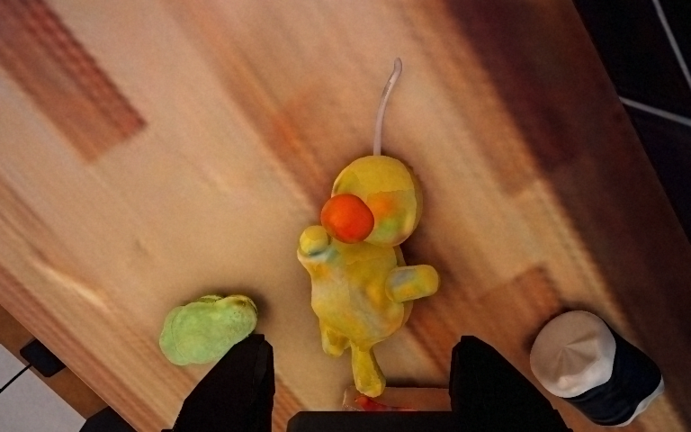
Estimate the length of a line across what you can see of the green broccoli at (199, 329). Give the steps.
Real span ≈ 3.6 cm
Endpoints: (161, 333), (256, 324)
Apparent span = sqrt((256 - 161)^2 + (333 - 324)^2) = 95 px
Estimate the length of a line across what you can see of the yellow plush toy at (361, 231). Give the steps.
Real span ≈ 4.1 cm
Endpoints: (299, 243), (418, 221)
Apparent span = sqrt((418 - 299)^2 + (243 - 221)^2) = 121 px
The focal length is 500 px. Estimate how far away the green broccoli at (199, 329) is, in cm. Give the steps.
Depth = focal length * real span / apparent span = 500 * 3.6 / 95 = 18.9 cm
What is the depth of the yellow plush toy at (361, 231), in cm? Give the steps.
Depth = focal length * real span / apparent span = 500 * 4.1 / 121 = 16.9 cm
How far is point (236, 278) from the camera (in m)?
0.199
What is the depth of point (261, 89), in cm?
17.1
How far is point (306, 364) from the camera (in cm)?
21.5
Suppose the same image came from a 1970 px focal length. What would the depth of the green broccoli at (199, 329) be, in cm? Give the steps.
Depth = focal length * real span / apparent span = 1970 * 3.6 / 95 = 74.7 cm
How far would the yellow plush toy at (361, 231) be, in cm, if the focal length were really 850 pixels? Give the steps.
Depth = focal length * real span / apparent span = 850 * 4.1 / 121 = 28.8 cm
